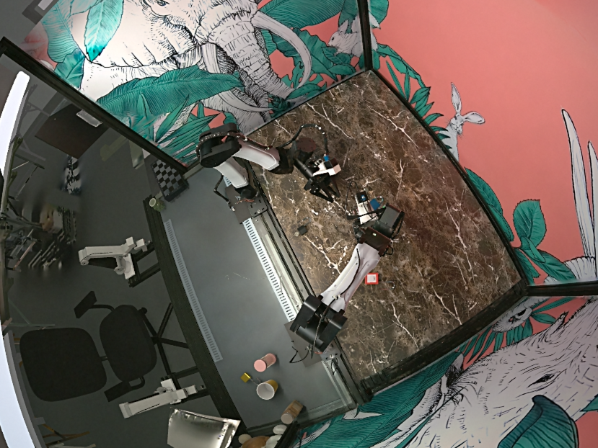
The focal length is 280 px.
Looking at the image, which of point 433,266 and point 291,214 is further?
point 291,214

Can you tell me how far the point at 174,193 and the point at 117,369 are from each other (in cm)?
131.4

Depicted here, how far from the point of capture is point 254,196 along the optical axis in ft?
3.568

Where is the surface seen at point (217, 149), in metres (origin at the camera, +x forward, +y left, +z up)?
(0.711, 0.220, 0.202)

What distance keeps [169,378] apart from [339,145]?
4.048 feet

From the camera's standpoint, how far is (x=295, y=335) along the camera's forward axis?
942mm

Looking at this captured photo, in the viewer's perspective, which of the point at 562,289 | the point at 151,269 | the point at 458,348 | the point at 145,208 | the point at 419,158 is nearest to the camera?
the point at 562,289

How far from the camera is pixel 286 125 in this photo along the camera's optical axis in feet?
3.797

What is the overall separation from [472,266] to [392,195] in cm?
39.9

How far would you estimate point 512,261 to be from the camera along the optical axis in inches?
32.78

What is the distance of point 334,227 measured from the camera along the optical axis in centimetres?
100.8

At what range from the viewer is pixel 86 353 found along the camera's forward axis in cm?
129.5

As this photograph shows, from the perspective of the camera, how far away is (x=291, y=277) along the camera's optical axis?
1006mm

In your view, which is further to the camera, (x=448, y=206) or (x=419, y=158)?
(x=419, y=158)

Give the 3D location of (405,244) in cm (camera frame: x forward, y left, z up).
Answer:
(93.3, -37.4, -7.4)

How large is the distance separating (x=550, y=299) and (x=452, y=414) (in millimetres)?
534

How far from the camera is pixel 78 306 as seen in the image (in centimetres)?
133.4
